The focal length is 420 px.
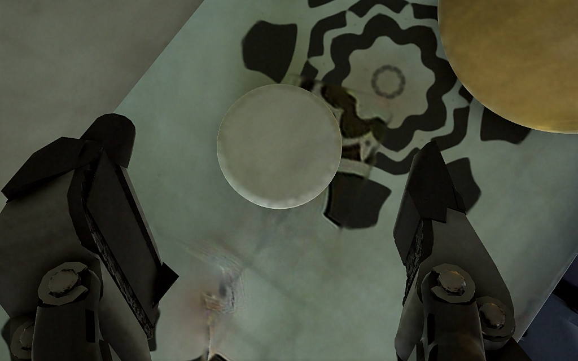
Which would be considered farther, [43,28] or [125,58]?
[125,58]

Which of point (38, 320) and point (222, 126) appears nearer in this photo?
point (38, 320)

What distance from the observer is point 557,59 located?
0.163 m

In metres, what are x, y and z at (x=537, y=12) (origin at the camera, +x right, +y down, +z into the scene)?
(0.093, -0.063, 0.158)

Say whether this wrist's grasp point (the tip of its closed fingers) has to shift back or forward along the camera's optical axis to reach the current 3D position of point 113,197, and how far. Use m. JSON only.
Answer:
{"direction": "back", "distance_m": 0.035}

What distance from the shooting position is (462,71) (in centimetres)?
20.9

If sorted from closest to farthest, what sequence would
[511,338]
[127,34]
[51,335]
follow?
[51,335], [511,338], [127,34]

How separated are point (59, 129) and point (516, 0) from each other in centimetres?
21.0

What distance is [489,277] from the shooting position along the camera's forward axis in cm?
9.4

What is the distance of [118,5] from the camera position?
0.184 metres

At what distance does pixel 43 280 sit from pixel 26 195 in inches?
0.73

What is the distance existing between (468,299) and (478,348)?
0.012 m

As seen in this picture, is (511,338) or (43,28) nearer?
(511,338)

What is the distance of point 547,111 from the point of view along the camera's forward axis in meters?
0.190

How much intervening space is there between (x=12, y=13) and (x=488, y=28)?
0.592 feet

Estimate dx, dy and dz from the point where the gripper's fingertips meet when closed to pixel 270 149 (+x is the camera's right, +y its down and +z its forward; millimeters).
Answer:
(-4, -6, 36)

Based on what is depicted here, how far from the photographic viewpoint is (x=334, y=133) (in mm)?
168

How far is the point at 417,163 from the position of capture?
4.65 inches

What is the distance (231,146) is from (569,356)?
772 millimetres

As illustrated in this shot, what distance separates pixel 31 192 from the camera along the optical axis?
84 mm

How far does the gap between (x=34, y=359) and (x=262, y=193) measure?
0.353 ft

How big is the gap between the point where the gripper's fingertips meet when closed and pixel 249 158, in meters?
0.037

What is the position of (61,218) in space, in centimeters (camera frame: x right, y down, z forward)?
(-4.4, 0.7, 8.1)

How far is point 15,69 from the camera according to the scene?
0.157 m

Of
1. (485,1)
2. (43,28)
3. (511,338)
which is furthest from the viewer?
(485,1)

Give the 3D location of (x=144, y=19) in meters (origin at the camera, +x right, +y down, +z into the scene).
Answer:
(-0.071, -0.079, 0.207)

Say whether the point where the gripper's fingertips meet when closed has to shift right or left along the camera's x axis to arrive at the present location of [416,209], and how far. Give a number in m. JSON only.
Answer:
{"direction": "right", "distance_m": 0.036}
